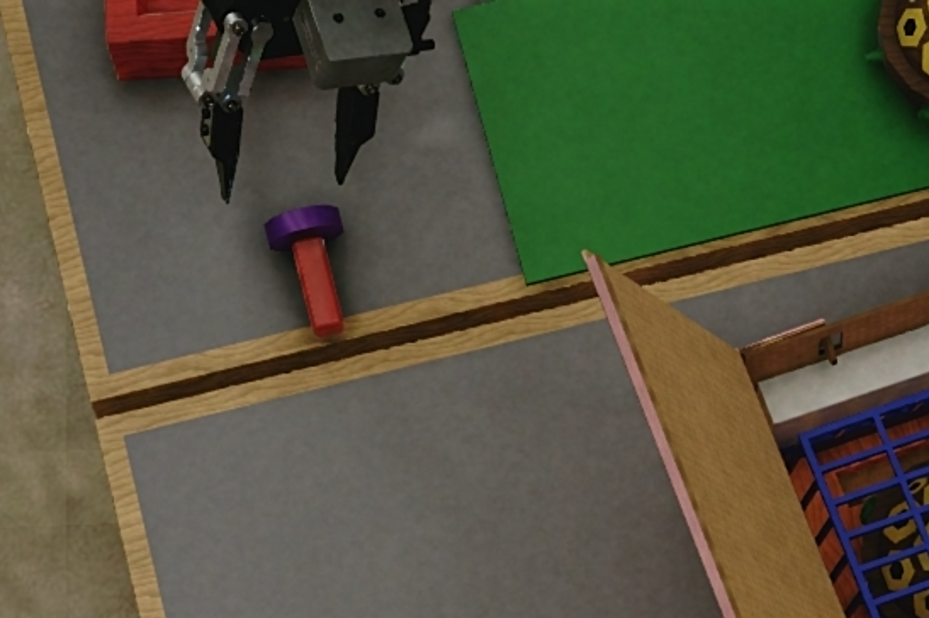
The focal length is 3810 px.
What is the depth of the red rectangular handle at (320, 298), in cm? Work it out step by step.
True span ≈ 5.0 cm
Opposite edges: (306, 237), (330, 336)
Apparent span = √((330 - 306)² + (336 - 237)²) = 102 px
Distance from the camera = focal length × true span / apparent span = 3810 × 5.0 / 102 = 186.8 cm
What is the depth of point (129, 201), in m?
1.935
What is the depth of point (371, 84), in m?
1.823
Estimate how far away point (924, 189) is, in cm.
193.9
